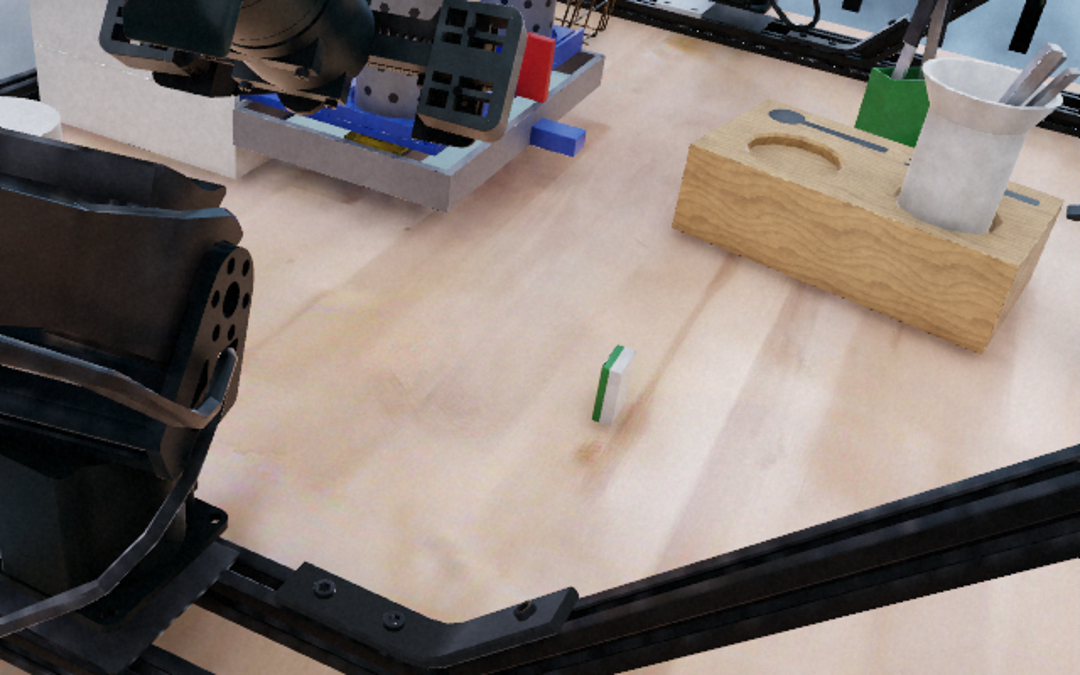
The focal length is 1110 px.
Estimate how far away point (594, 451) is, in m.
0.546
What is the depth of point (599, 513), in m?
0.509
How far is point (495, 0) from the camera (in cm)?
82.2
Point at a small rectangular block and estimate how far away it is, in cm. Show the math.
Location: (610, 407)
Edge pixels: (604, 424), (622, 346)
Size in the image = √((622 − 604)² + (424 − 346)²) = 80 px
Real size ≈ 4.1 cm
Depth = focal length × real size ÷ size in the image = 1110 × 4.1 ÷ 80 = 56.9 cm
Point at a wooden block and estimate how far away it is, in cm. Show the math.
Location: (839, 193)
Edge pixels: (690, 144), (1029, 279)
Size in the image = √((1029 − 690)² + (279 − 144)²) = 365 px
Real size ≈ 22.4 cm
Depth = focal length × real size ÷ size in the image = 1110 × 22.4 ÷ 365 = 68.1 cm
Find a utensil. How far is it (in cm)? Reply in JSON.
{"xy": [1018, 93], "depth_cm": 61.7}
